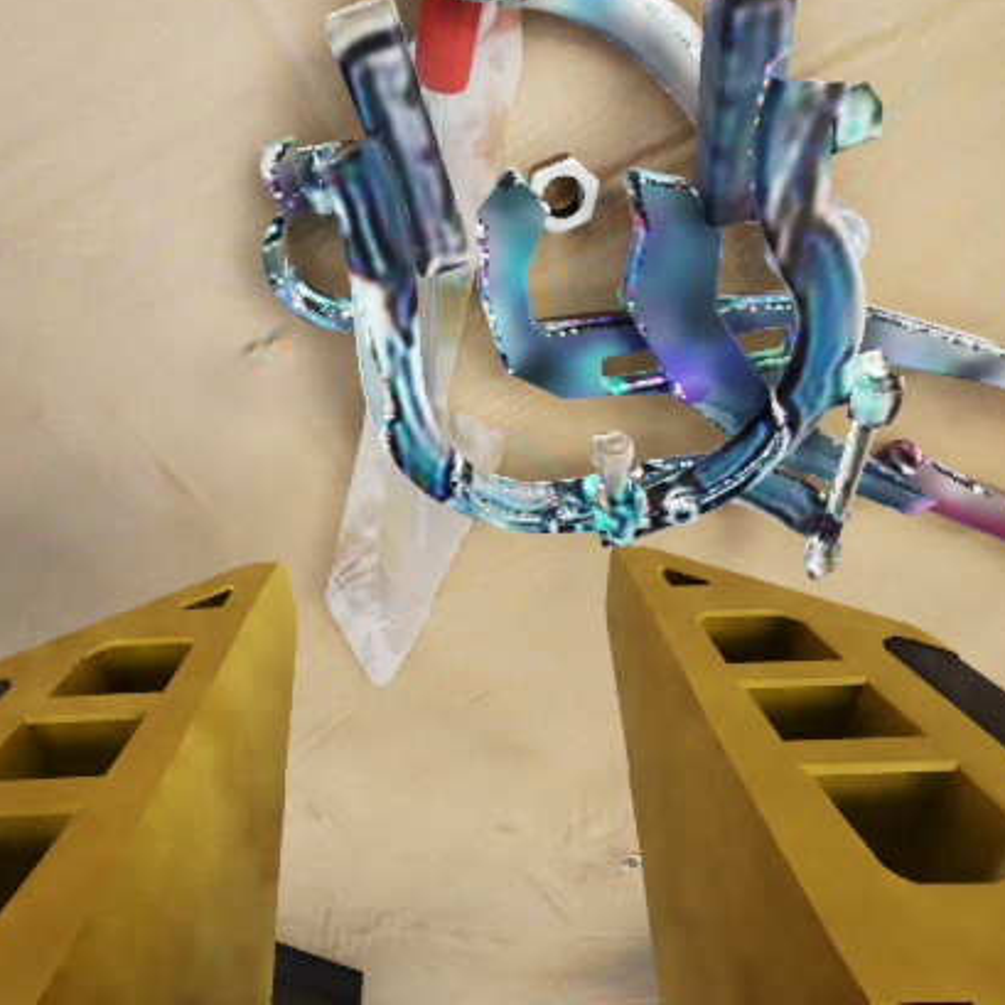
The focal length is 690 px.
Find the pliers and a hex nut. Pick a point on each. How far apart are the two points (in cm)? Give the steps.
Pliers: pixel (703, 377), depth ≈ 15.5 cm
Hex nut: pixel (578, 207), depth ≈ 14.7 cm
Gap across the image ≈ 4.6 cm
Depth gap = 15.5 - 14.7 = 0.8 cm
Total distance = sqrt(gap across the image^2 + depth gap^2) = sqrt(4.6^2 + 0.8^2) = 4.7 cm
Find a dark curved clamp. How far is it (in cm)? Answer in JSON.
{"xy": [767, 170], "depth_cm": 12.2}
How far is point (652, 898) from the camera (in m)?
0.077
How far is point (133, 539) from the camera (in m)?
0.200
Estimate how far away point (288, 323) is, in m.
0.165
